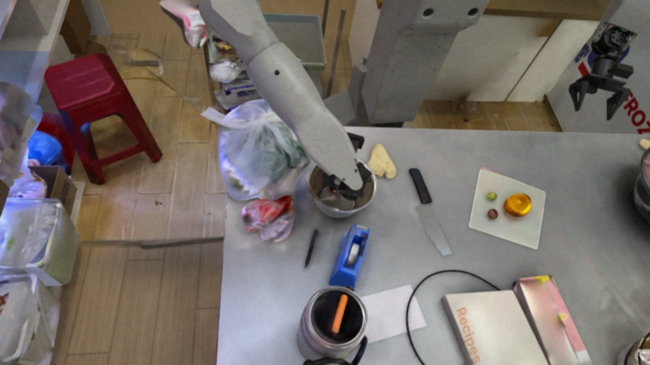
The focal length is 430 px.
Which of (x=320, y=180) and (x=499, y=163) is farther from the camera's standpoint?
(x=499, y=163)

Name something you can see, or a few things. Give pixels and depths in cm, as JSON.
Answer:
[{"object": "red plastic stool", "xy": [79, 103], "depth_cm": 166.1}, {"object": "blue tape dispenser", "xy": [352, 246], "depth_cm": 101.0}, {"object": "metal canister", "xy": [331, 323], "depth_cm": 79.9}]

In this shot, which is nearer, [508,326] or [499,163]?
[508,326]

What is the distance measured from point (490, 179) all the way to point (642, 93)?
1.25 metres

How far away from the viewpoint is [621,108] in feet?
6.81

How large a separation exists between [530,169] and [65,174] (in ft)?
5.85

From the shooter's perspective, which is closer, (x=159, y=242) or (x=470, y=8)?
(x=470, y=8)

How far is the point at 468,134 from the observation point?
1.36 m

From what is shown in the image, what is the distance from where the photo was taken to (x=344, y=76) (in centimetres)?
256.9

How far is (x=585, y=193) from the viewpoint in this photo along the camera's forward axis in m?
1.29

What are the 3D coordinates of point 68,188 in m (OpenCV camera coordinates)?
(-1.089, 0.026, 1.810)

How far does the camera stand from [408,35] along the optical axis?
1.17m

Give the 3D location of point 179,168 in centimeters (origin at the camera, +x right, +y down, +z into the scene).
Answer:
(-71.8, -7.0, 209.9)

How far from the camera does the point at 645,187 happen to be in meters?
1.23

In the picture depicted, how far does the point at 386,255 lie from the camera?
1.11 m

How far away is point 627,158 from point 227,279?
1313 mm

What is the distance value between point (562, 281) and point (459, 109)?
5.186 ft

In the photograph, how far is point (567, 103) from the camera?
2447 mm
